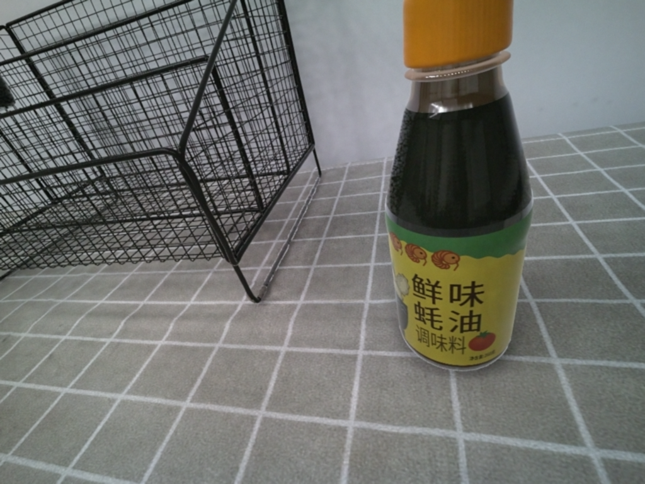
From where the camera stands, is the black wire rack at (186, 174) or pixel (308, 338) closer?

The black wire rack at (186, 174) is closer.

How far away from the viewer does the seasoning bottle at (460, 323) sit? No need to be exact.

Maybe 13 centimeters.

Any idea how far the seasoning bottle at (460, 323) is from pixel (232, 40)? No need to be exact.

About 23 centimeters apart.

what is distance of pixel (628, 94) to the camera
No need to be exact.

32 centimeters.

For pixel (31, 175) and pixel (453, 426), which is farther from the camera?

Pixel (31, 175) sits farther back.

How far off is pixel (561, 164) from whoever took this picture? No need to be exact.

30 centimeters from the camera.

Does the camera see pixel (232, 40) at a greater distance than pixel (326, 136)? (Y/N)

N

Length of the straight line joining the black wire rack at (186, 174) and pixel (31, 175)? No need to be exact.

That's roughly 11 centimeters.

